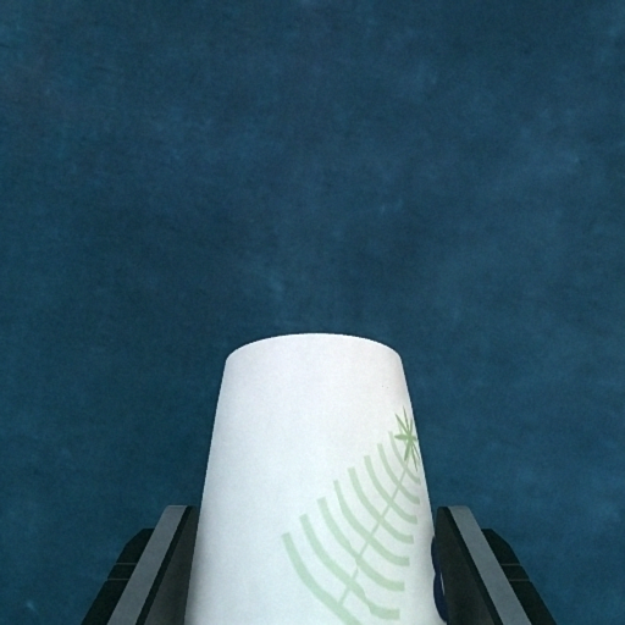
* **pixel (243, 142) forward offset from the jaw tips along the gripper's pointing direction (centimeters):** 11
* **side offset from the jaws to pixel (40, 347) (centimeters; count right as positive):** -13
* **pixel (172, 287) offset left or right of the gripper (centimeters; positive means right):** -6
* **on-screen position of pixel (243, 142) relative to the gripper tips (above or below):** above
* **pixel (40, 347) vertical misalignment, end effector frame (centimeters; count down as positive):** -2
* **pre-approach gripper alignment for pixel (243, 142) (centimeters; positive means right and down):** (-3, -11)
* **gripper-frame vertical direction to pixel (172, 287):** up
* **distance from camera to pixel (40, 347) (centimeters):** 20
